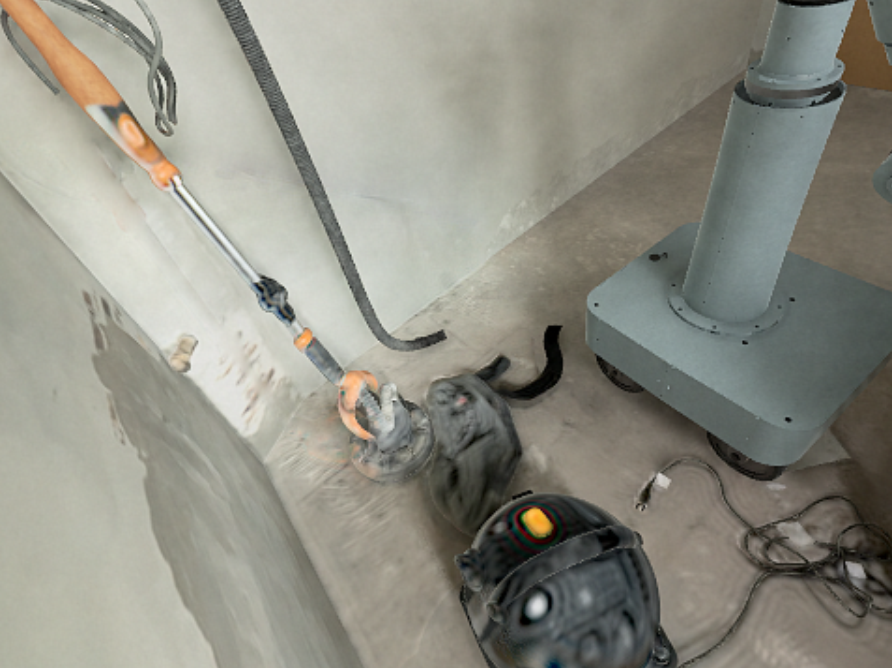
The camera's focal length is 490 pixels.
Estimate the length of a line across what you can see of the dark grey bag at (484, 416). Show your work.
Physical span: about 30.5 cm
Edge pixels: (428, 391), (517, 432)
Apparent span = sqrt((517 - 428)^2 + (432 - 391)^2) = 98 px
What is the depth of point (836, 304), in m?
1.112
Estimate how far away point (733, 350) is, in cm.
107.8
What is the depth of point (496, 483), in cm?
128.5
